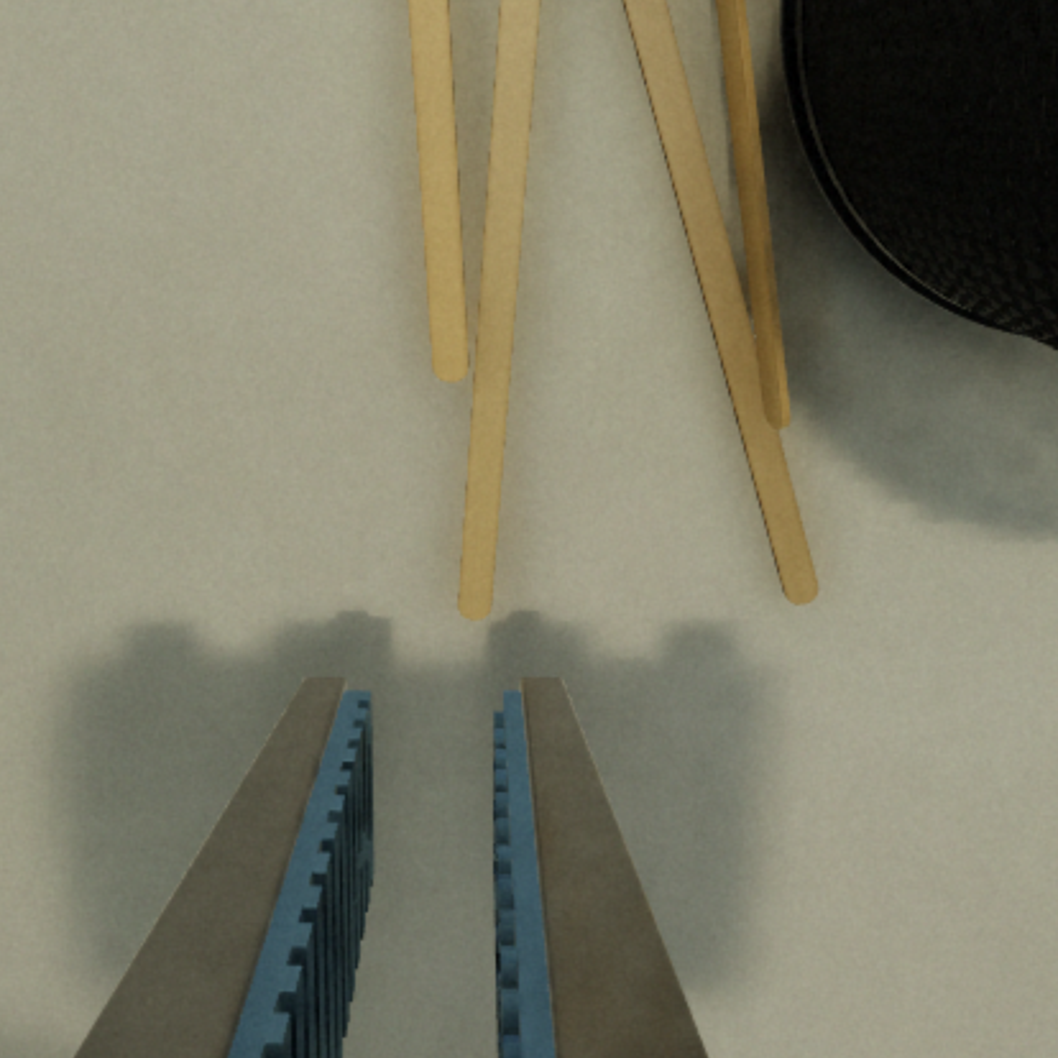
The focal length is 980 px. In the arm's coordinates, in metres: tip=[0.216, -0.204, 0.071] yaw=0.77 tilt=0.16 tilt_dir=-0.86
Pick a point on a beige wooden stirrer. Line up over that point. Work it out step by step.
Beige wooden stirrer: pixel (504, 198)
Going straight down, the gripper lands at: (446, 625)
Error right in the image ≈ 0.009 m
Error up in the image ≈ 0.061 m
Image right, in the arm's axes = (cos(yaw), sin(yaw)) = (cos(0.77), sin(0.77)) = (0.718, 0.696)
Image up, in the arm's axes = (-sin(yaw), cos(yaw)) = (-0.696, 0.718)
Move = error right × image right + error up × image up = 0.009 × (0.718, 0.696) + 0.061 × (-0.696, 0.718) = (-0.036, 0.050) m
Goal = tip + move = (0.216, -0.204) + (-0.036, 0.050) = (0.180, -0.154) m
Distance to move = √((-0.036)² + 0.050²) = 0.062 m
Lined up before moving (within 0.02 m)? 0.062 ≥ 0.02, so no
